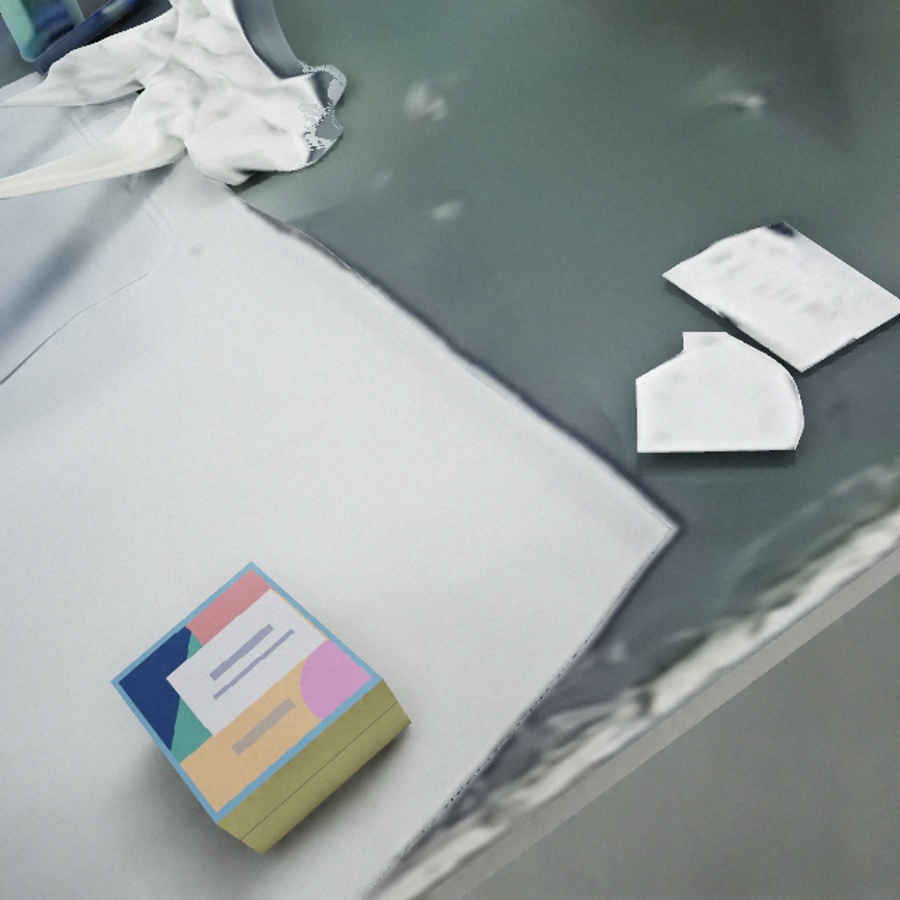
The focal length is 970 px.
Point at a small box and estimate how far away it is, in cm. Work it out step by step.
Pixel: (381, 729)
Endpoints: (252, 847), (404, 712)
Size in pixels = sqrt((404 - 252)^2 + (847 - 712)^2) = 203 px
Actual size: about 5.1 cm
Distance from the camera = focal length * actual size / size in pixels = 970 * 5.1 / 203 = 24.4 cm
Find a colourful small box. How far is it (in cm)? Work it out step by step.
Pixel: (235, 715)
Endpoints: (171, 764), (326, 628)
Size in pixels = sqrt((326 - 171)^2 + (764 - 628)^2) = 206 px
Actual size: about 5.0 cm
Distance from the camera = focal length * actual size / size in pixels = 970 * 5.0 / 206 = 23.5 cm
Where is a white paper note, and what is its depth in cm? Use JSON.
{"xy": [746, 272], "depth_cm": 33.4}
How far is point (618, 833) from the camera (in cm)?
97.0
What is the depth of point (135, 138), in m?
0.43
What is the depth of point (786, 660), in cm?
103.7
